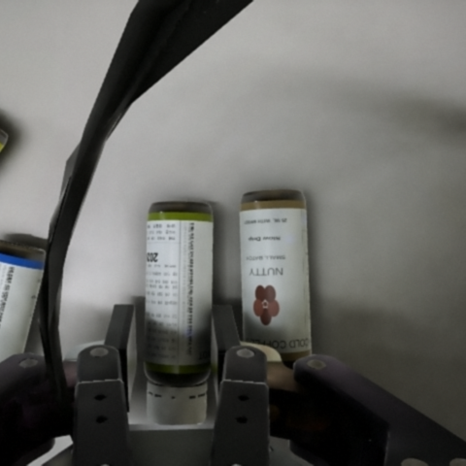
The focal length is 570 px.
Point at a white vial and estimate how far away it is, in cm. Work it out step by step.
Location: (190, 315)
Opposite edges: (176, 386), (180, 201)
Size in pixels = sqrt((180 - 176)**2 + (386 - 201)**2) = 185 px
Real size ~ 6.4 cm
Distance from the camera = focal length * real size / size in pixels = 570 * 6.4 / 185 = 19.7 cm
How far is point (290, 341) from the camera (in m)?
0.194
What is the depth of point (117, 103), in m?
0.068
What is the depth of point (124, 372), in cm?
17.0
